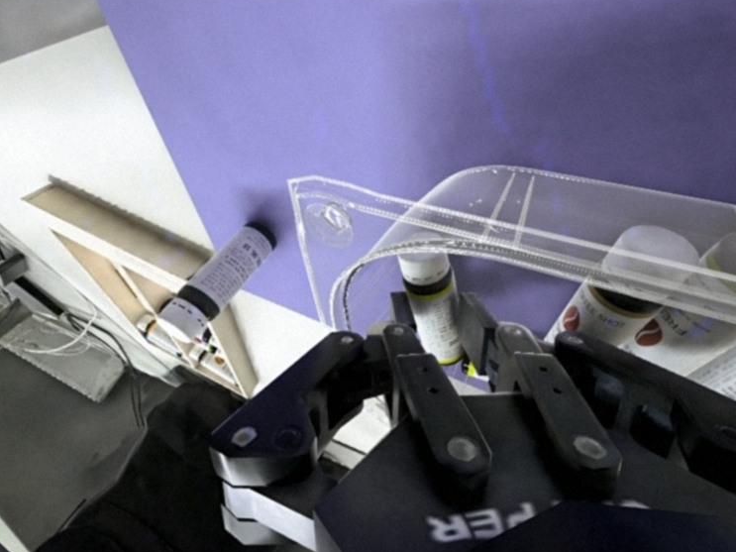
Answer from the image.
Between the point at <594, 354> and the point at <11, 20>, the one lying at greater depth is the point at <11, 20>.
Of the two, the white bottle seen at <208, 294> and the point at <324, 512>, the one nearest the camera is the point at <324, 512>.
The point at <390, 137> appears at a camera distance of 0.14 m.
